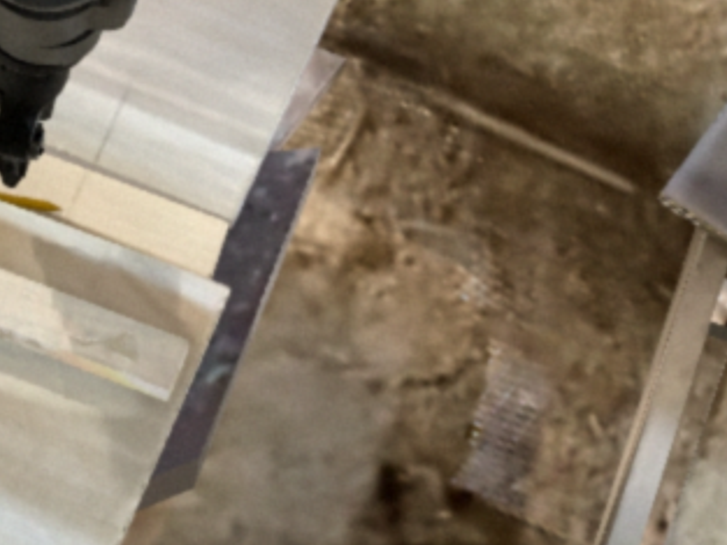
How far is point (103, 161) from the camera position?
370.4cm

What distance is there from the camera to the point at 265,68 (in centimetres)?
372.9

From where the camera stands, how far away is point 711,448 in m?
4.192

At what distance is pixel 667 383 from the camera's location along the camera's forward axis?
4.175m

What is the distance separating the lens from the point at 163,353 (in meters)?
3.620

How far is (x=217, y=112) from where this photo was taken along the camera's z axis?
371.8 centimetres

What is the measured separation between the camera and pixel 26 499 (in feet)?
11.882

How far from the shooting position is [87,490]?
11.895 ft
